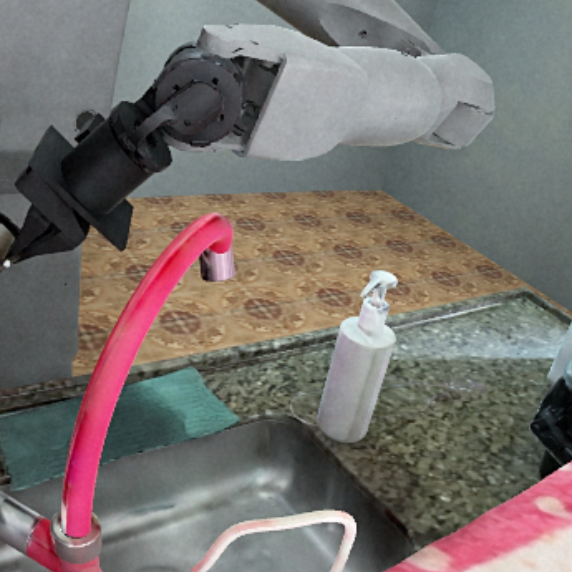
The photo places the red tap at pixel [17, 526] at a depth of 356 mm.
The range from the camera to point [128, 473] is 789 mm.
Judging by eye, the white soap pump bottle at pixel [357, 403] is 822 mm from the camera.
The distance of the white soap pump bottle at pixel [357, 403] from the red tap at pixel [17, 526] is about 535 mm.
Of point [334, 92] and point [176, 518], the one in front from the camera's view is point [334, 92].
